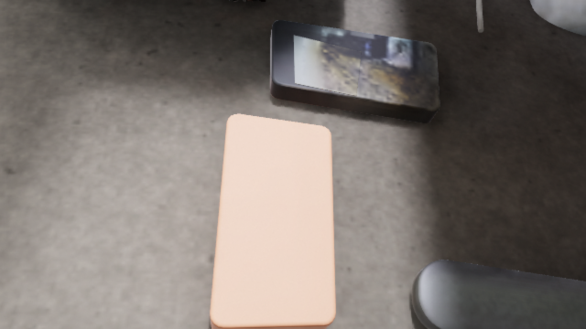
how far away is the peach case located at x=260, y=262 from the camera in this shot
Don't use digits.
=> four hundred twenty-one millimetres
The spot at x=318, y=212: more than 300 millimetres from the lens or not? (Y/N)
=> Y
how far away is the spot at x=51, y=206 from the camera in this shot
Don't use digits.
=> four hundred eighty-four millimetres
